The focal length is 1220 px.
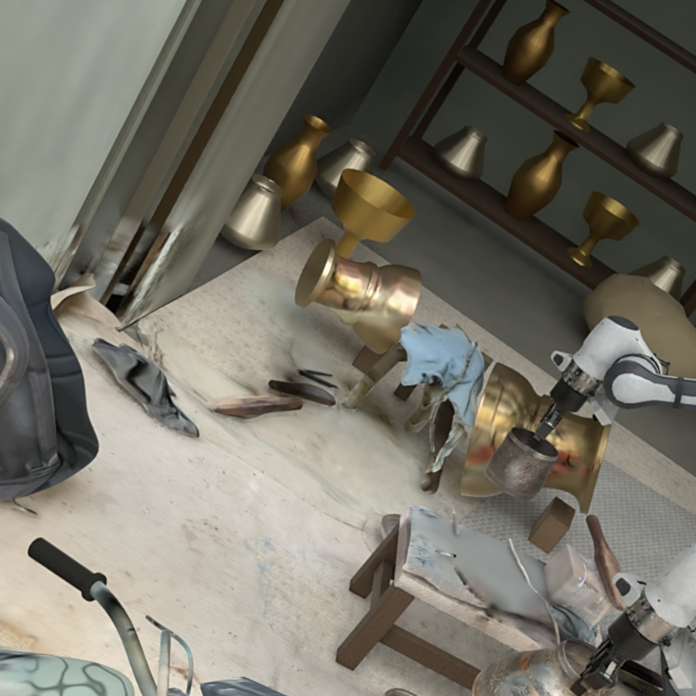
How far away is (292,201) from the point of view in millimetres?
4260

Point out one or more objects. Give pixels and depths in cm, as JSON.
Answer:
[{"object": "small metal cup", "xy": [522, 470], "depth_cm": 263.9}, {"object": "dark gray cloth", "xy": [131, 362], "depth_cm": 285.6}, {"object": "black backpack", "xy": [34, 422], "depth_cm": 223.1}]

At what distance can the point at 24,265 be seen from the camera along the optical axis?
7.280 feet

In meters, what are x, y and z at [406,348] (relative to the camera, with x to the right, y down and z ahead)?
(0.154, 0.001, 3.215)

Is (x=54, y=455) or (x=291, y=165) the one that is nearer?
(x=54, y=455)

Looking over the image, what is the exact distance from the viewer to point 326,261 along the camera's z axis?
133.86 inches

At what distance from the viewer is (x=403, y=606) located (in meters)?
2.417

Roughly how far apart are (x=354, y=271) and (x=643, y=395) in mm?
1171

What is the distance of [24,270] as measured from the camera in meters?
2.216

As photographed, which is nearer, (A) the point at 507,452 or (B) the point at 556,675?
(B) the point at 556,675

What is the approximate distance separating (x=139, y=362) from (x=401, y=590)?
2.862 feet

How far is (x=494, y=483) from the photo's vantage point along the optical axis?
2667 millimetres

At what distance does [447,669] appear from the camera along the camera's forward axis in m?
2.491

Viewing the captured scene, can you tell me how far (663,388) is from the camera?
8.157ft

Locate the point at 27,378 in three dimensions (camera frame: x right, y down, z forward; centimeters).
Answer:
(-58.7, 5.5, 221.1)

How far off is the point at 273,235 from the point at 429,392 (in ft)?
3.112

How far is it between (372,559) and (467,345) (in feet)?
2.668

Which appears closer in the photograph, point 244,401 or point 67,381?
point 67,381
